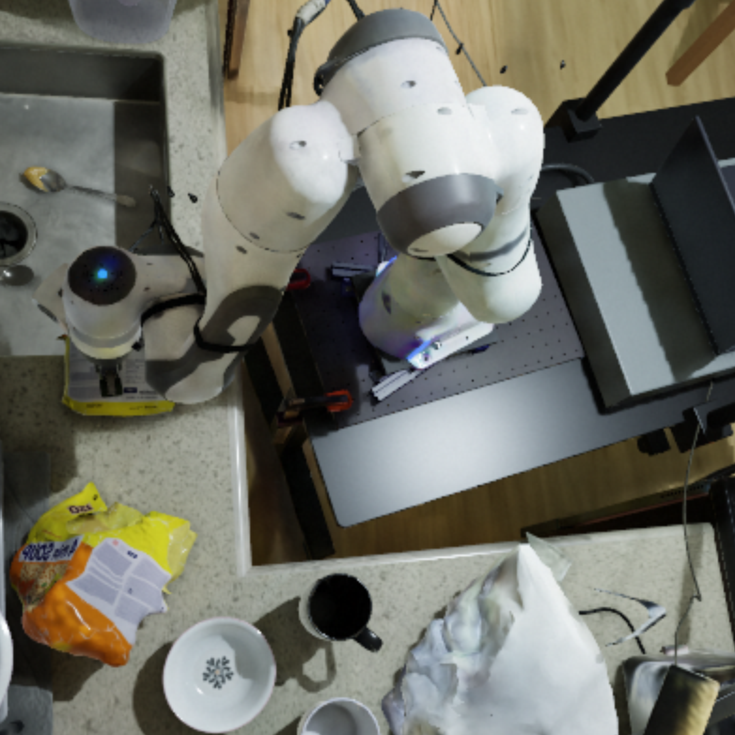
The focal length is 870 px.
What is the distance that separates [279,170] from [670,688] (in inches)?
21.01

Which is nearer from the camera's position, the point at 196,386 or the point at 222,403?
the point at 196,386

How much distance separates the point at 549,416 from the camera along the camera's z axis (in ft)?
4.785

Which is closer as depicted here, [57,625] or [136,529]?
[57,625]

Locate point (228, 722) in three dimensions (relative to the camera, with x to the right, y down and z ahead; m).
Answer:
(-0.184, 0.473, 1.158)

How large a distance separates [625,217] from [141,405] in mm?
865

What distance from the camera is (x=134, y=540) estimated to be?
118.6 cm

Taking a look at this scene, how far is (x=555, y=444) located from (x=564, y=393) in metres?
0.093

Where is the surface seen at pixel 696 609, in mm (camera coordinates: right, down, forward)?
(545, 402, 1412)

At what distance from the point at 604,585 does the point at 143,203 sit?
1.018 m

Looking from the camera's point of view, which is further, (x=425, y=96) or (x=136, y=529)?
(x=136, y=529)

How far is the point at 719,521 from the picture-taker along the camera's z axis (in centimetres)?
144.1

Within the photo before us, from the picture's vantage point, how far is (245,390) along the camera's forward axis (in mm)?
2238

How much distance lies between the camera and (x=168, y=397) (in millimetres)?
1005

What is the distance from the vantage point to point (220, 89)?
1488 mm

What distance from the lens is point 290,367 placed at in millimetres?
1384

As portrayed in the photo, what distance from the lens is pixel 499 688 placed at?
1.140 meters
